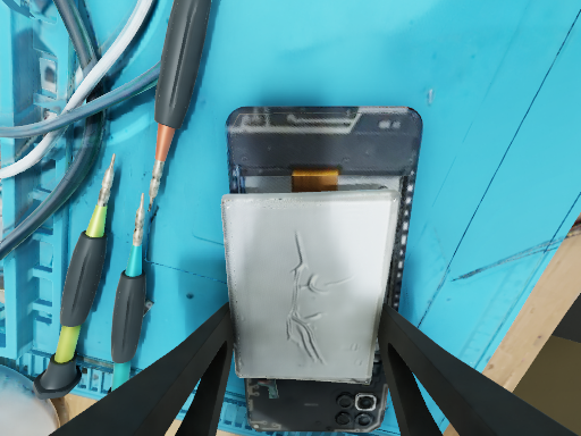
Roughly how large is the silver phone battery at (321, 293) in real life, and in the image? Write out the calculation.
Real size: about 5.9 cm
Edges: (229, 297), (384, 291)
Apparent size = sqrt((384 - 229)^2 + (297 - 291)^2) = 155 px
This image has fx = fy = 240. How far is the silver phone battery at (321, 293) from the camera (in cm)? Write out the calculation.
Distance = focal length * real size / apparent size = 240 * 5.9 / 155 = 9.1 cm
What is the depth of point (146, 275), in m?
0.118
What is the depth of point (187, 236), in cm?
11.3
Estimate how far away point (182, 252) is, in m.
0.115
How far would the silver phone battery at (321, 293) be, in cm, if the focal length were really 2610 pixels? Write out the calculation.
Distance = focal length * real size / apparent size = 2610 * 5.9 / 155 = 99.3 cm
